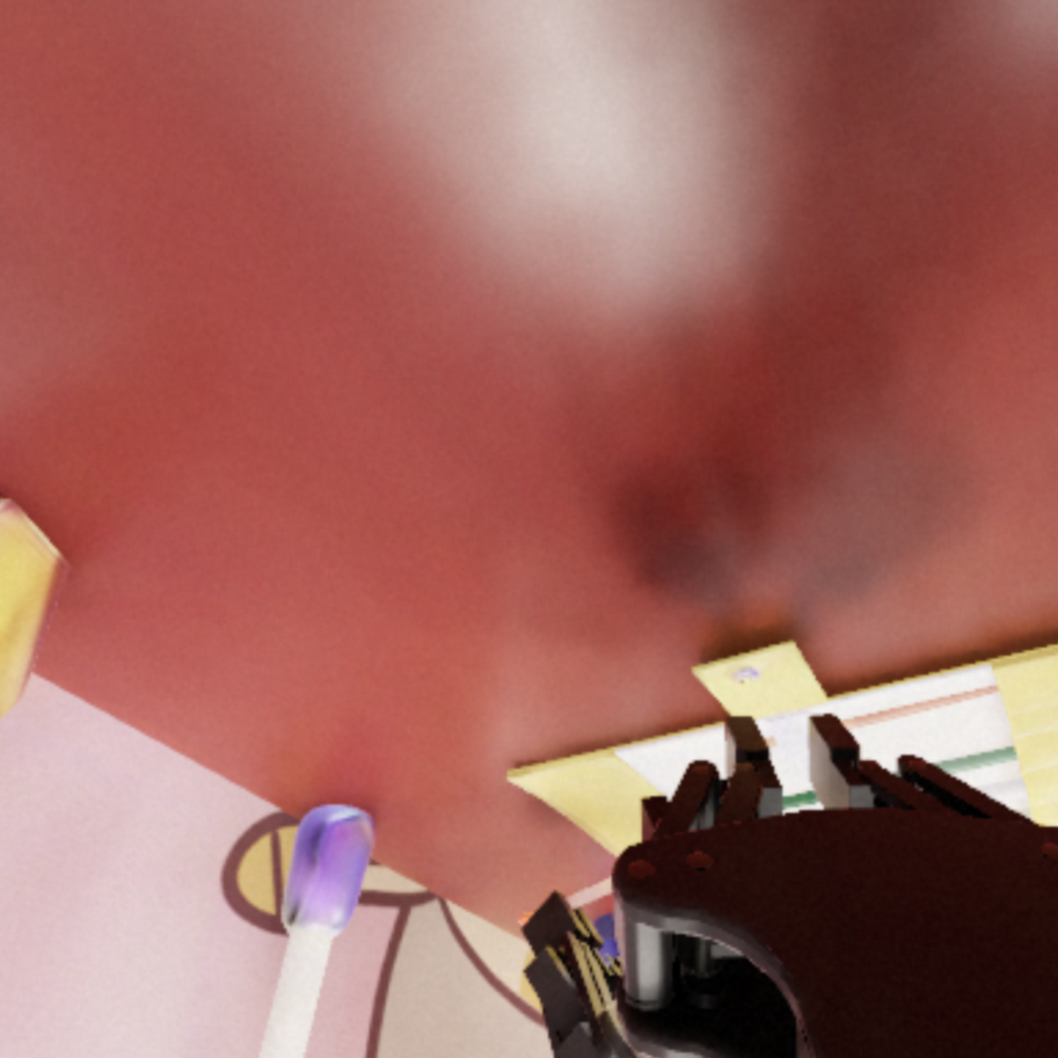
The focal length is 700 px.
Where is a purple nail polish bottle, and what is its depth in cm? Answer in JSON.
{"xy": [329, 899], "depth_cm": 26.7}
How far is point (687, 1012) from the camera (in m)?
0.114
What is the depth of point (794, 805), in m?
0.276
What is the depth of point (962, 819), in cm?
12.8
